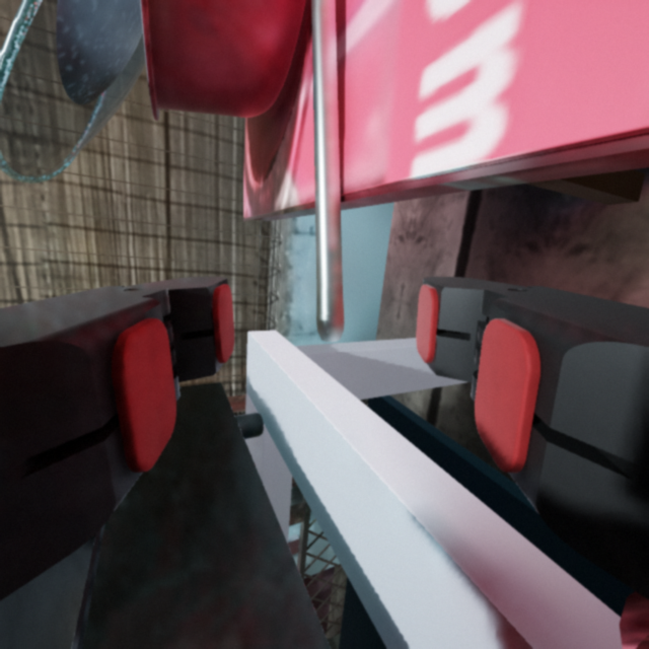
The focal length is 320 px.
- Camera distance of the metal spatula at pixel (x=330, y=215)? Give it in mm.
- 159 mm
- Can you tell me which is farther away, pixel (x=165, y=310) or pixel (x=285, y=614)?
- pixel (x=285, y=614)
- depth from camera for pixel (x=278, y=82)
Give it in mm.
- 228 mm
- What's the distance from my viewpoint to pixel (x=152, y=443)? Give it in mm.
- 78 mm
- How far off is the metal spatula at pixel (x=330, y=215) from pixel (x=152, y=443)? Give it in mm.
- 123 mm
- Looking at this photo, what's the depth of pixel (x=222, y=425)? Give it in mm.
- 264 mm
